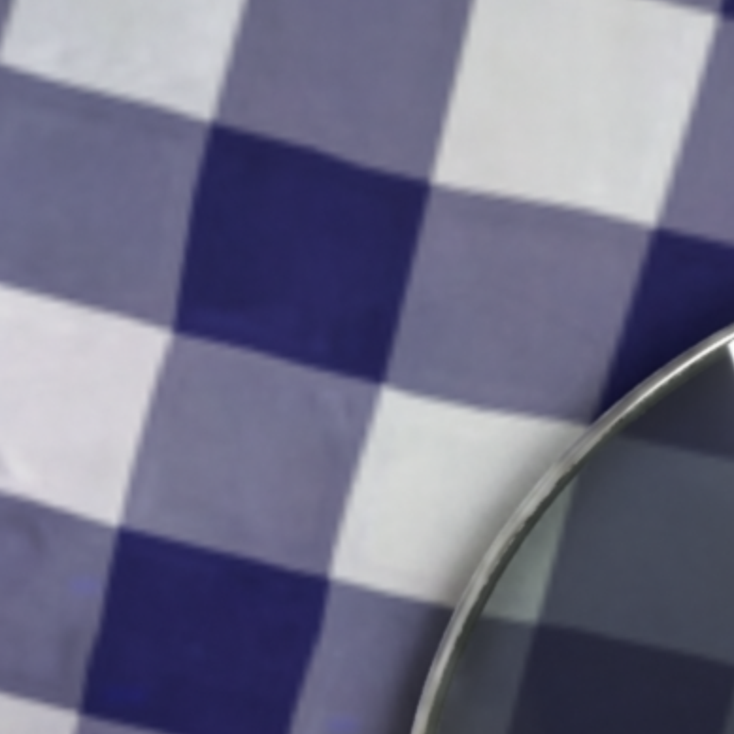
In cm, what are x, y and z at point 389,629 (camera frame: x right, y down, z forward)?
(0.5, 5.4, 25.7)

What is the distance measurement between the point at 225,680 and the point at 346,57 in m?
0.126

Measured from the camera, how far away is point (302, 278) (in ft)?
0.823

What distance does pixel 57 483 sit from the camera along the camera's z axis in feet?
0.837

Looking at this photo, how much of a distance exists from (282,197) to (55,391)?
5.9cm

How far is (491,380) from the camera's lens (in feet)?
0.827

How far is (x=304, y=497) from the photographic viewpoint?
25.5 cm

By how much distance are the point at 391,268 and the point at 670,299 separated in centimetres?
5.5

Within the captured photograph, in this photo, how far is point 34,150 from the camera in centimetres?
24.9

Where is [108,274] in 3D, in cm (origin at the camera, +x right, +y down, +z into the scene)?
(-5.0, -1.8, 25.1)

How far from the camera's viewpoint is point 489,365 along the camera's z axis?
0.252m

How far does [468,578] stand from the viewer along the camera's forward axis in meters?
0.256

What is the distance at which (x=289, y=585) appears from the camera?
256mm

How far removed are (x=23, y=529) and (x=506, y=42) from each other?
0.442 ft

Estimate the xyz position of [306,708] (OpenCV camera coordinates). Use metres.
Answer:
(-0.013, 0.071, 0.258)

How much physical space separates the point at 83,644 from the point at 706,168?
0.513ft

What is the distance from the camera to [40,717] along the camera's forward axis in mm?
259

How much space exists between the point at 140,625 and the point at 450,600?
0.063m
